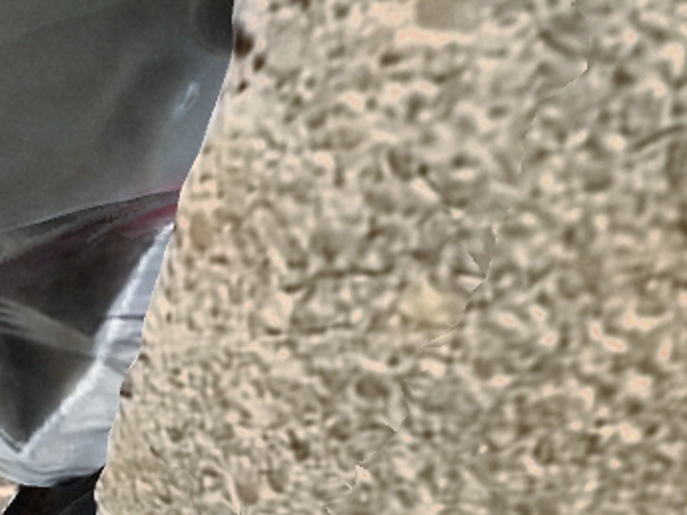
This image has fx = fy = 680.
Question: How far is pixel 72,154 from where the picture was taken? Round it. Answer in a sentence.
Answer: The distance between the lens and pixel 72,154 is 17 centimetres.

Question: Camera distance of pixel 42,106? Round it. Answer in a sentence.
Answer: The z-distance from the camera to pixel 42,106 is 14 centimetres.

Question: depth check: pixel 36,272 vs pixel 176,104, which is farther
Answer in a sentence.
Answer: Comparing pixel 176,104 and pixel 36,272, the more distant object is pixel 36,272.

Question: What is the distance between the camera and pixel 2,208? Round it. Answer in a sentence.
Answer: Looking through the camera, pixel 2,208 is about 16 centimetres away.

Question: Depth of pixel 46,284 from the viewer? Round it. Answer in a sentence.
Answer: Pixel 46,284 lies at roughly 24 centimetres from the camera.

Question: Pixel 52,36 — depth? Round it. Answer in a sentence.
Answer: The range from the camera to pixel 52,36 is 13 centimetres.

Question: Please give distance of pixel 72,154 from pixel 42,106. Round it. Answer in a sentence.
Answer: Measured point to point, pixel 72,154 and pixel 42,106 are 3 centimetres apart.

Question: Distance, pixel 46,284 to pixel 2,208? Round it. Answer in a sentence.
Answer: The 3D distance between pixel 46,284 and pixel 2,208 comes to 9 centimetres.

